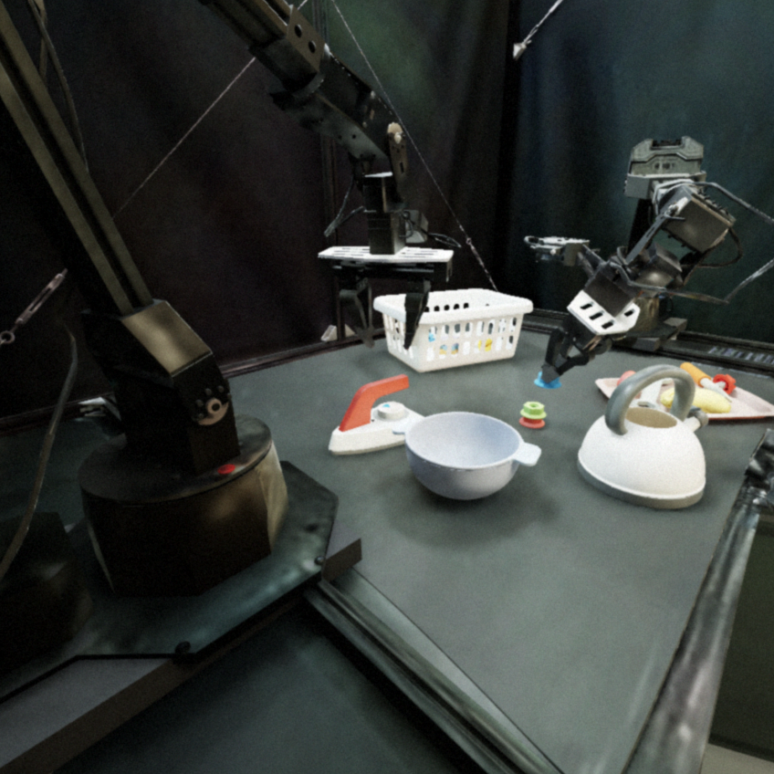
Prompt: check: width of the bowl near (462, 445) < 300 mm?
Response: yes

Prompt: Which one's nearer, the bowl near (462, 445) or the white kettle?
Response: the white kettle

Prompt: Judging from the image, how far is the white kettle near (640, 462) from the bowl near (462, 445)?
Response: 182 mm

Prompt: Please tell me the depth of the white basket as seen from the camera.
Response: 791 mm

